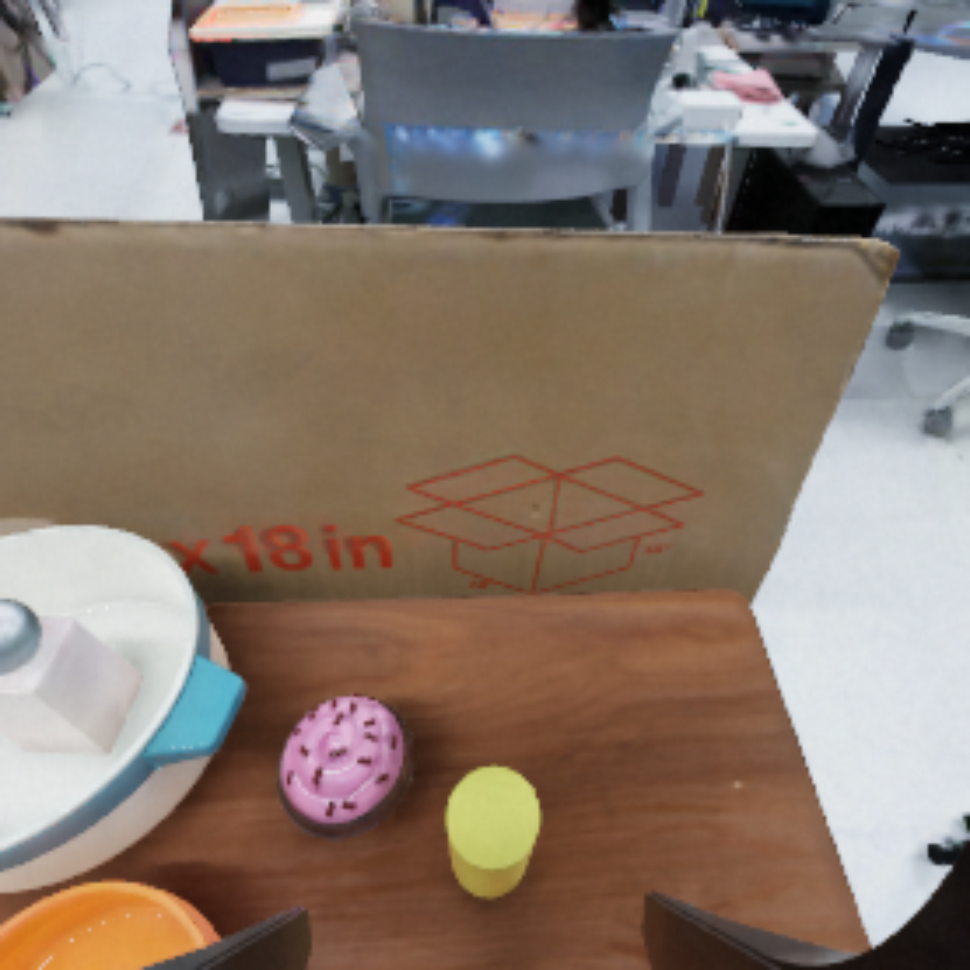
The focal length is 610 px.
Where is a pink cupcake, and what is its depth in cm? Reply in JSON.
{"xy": [341, 782], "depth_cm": 21.0}
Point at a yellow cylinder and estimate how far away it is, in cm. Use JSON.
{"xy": [488, 817], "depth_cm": 19.4}
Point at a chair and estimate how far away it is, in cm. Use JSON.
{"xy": [460, 103], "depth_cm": 90.5}
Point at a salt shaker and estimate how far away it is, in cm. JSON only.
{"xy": [12, 670], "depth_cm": 21.1}
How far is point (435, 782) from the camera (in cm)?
25.5
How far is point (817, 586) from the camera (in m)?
1.241
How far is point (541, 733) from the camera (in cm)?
27.1
